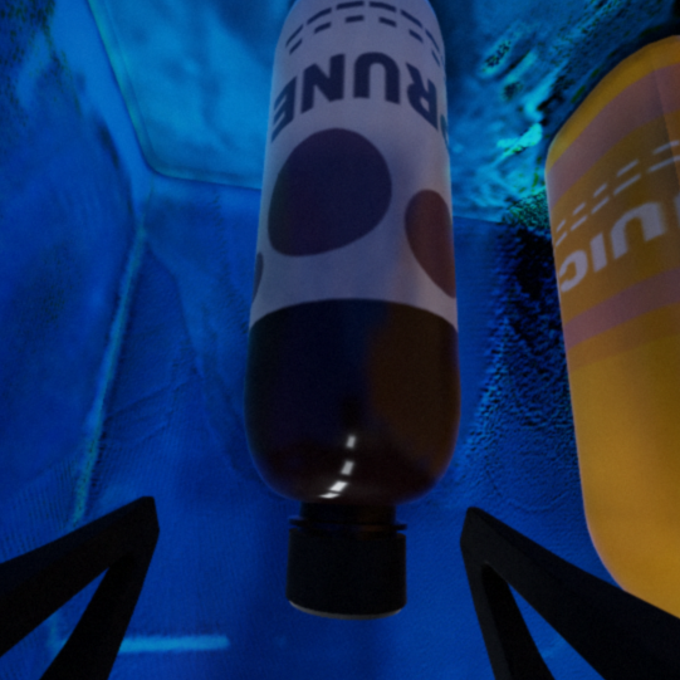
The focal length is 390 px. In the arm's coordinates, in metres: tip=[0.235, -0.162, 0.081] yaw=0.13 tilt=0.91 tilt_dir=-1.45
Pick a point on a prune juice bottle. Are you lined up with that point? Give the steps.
Prune juice bottle: pixel (338, 280)
Spot straight below the gripper: (331, 62)
Error right in the picture ≈ 0.004 m
Error up in the picture ≈ 0.033 m (measured parallel to the ground, though from here the point appears below the landing spot)
Picture right, in the arm's axes = (cos(yaw), sin(yaw)) = (cos(0.13), sin(0.13)) = (0.992, 0.130)
Picture up, in the arm's axes = (-sin(yaw), cos(yaw)) = (-0.130, 0.992)
Move = error right · picture right + error up · picture up = 0.004 · (0.992, 0.130) + 0.033 · (-0.130, 0.992) = (0.000, 0.033) m
Goal = tip + move = (0.235, -0.162) + (0.000, 0.033) = (0.235, -0.129) m
Length of the move = √(0.000² + 0.033²) = 0.033 m
Lined up (within 0.02 m)? 0.033 ≥ 0.02, so no
